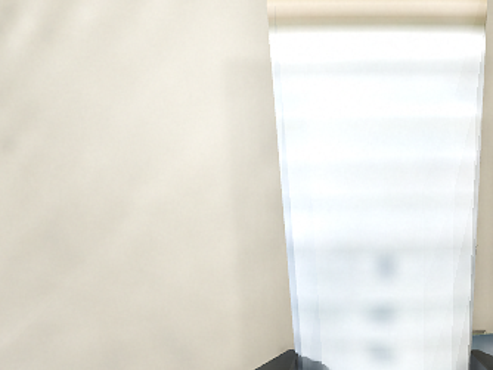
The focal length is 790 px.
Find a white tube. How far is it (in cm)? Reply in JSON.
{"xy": [396, 366], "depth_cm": 11.5}
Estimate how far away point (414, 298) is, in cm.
11.7
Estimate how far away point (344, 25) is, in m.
0.124
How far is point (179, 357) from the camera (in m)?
0.157
